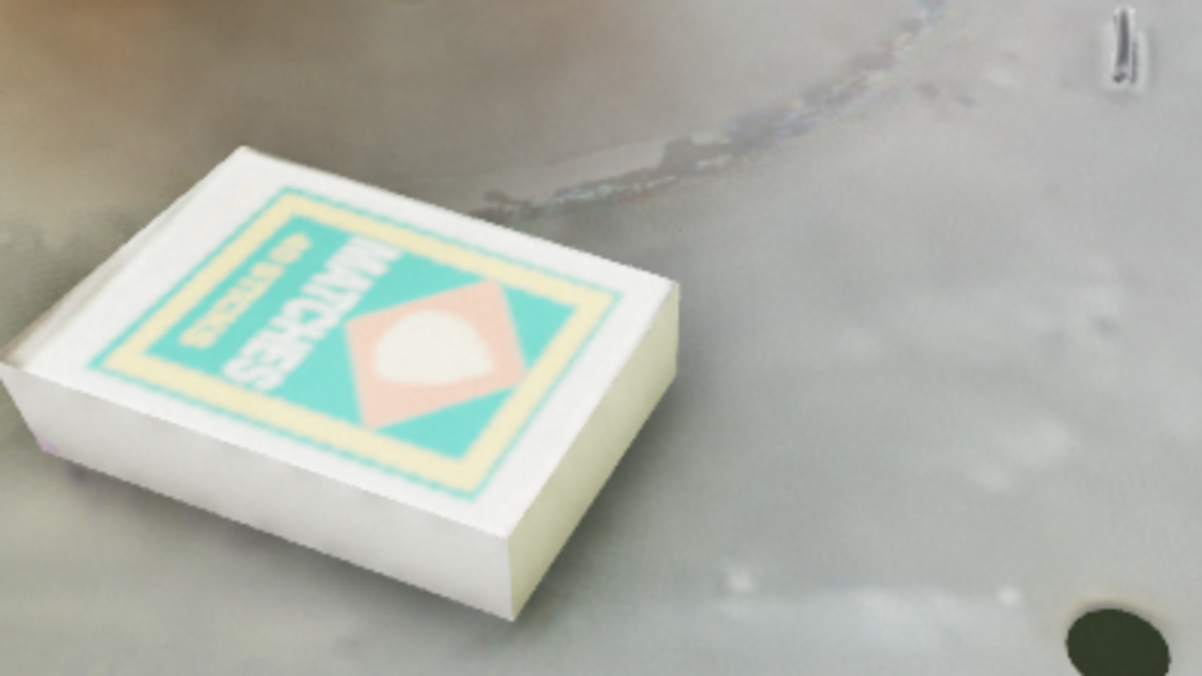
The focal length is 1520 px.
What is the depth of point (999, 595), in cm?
13.5
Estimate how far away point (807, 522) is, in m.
0.140
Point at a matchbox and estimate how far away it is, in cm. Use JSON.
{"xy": [473, 440], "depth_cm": 13.0}
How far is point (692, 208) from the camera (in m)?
0.167
